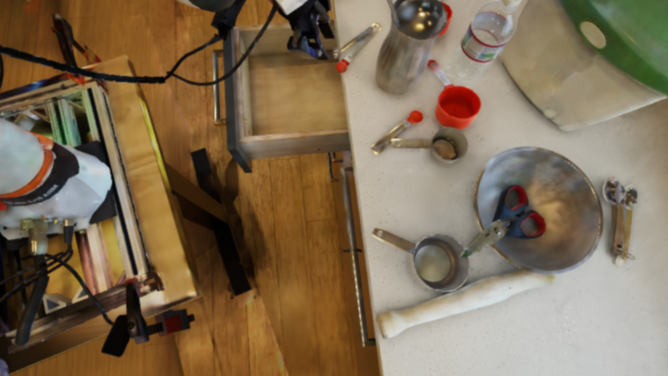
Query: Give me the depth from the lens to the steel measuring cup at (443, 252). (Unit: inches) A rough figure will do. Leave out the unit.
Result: 22
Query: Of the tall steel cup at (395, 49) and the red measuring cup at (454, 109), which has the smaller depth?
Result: tall steel cup
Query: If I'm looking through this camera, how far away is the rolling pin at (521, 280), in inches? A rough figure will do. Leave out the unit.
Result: 21
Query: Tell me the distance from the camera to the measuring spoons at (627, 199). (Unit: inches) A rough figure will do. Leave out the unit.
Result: 24
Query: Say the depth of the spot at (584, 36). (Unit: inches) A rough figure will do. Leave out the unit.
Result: 18
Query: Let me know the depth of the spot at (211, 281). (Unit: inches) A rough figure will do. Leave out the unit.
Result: 56
